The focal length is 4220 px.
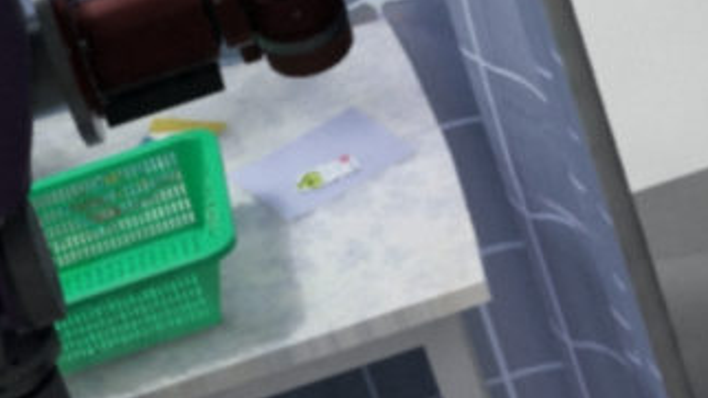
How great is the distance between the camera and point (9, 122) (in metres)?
3.792

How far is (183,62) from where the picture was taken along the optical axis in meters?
3.823

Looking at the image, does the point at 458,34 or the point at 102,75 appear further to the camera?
the point at 458,34

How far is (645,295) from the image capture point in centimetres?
377.5

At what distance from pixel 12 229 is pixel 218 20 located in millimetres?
286

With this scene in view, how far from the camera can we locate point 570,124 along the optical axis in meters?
3.946

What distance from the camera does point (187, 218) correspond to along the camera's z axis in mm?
4360

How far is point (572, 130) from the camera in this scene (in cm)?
394.9

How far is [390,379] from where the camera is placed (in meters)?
4.884

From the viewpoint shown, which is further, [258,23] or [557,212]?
[557,212]

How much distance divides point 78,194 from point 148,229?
0.082 metres

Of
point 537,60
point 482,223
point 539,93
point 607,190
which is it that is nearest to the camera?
point 607,190

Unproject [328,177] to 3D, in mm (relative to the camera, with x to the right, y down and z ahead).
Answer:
(-26, -23, 4381)

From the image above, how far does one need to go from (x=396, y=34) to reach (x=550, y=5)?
1045 millimetres

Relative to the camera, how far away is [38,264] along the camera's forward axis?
153.01 inches

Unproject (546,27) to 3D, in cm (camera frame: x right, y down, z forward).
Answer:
(17.0, -15.1, 372.1)

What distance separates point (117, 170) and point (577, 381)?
57.1 cm

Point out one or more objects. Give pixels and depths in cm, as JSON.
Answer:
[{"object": "green plastic bin", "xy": [135, 308], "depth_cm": 427.0}, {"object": "lavender sheet", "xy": [256, 177], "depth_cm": 442.6}, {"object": "white sticker", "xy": [333, 170], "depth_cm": 439.0}]
